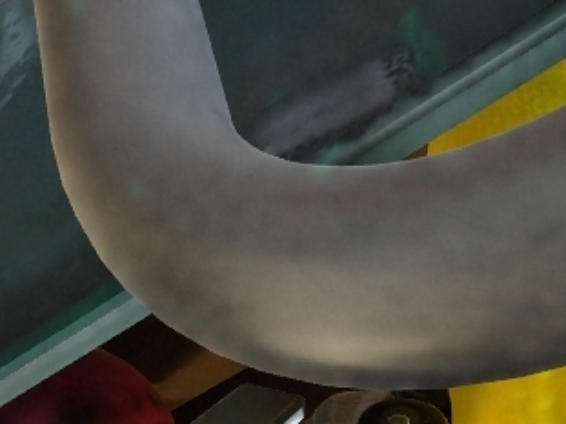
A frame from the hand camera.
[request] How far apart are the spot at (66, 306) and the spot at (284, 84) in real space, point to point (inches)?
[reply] 1.8 inches
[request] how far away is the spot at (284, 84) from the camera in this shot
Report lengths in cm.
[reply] 14.3 centimeters
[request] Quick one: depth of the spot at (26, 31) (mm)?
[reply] 209 millimeters
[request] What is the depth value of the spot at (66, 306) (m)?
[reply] 0.141 meters
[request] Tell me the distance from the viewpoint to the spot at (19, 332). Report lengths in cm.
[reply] 14.4 centimeters
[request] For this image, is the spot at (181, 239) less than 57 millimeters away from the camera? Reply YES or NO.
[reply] NO
